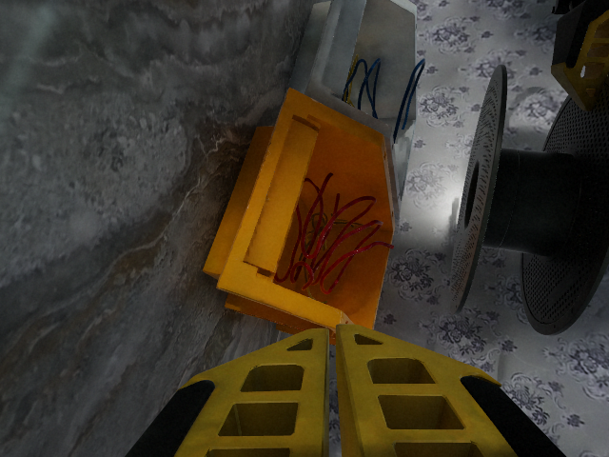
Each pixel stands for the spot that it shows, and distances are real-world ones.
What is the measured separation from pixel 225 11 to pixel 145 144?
89 millimetres

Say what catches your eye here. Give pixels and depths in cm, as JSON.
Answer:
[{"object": "dark grey round spool", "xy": [569, 184], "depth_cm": 24.4}, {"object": "blue cable", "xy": [359, 61], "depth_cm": 30.3}, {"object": "red cable", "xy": [303, 237], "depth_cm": 25.2}]

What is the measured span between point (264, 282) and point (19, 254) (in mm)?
94

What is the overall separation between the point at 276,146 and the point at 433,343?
1.048 feet

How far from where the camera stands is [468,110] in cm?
47.4

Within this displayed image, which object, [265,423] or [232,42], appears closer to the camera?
[265,423]

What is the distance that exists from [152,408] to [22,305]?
92mm

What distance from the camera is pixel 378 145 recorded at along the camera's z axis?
0.729 ft

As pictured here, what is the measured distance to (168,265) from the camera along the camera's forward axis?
0.179 meters

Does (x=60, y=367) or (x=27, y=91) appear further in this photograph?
(x=60, y=367)

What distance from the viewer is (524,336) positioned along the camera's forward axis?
0.385 meters

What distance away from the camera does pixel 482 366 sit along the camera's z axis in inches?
15.31

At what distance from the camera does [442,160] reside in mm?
466

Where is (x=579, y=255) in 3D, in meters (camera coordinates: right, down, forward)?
(0.174, 0.017, 0.224)

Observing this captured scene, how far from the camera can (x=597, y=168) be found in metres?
0.220

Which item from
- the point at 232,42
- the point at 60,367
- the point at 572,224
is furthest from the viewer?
the point at 572,224

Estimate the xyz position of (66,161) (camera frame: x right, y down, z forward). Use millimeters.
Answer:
(-80, -22, 125)

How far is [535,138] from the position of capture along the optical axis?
0.439 meters
